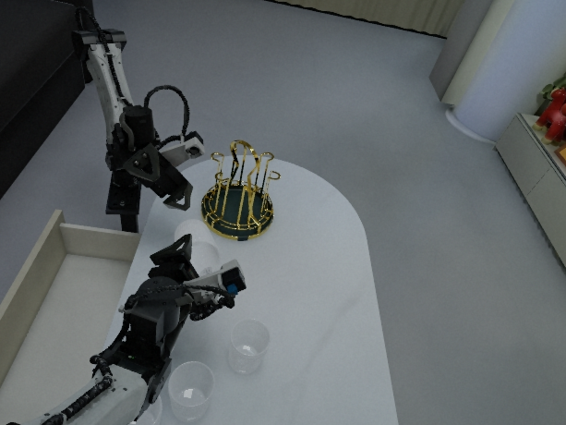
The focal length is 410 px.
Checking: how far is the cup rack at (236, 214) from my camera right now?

3.7 feet

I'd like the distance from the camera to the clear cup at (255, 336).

2.8 feet

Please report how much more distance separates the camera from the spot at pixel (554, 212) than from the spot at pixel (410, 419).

2.2 feet

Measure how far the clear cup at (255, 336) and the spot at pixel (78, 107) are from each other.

5.3 feet

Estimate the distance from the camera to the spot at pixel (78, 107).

6.4 feet

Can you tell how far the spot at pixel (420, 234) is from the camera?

5.9 feet

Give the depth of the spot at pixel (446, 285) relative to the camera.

5.3 feet

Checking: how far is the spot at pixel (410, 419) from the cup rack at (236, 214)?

2.6 feet

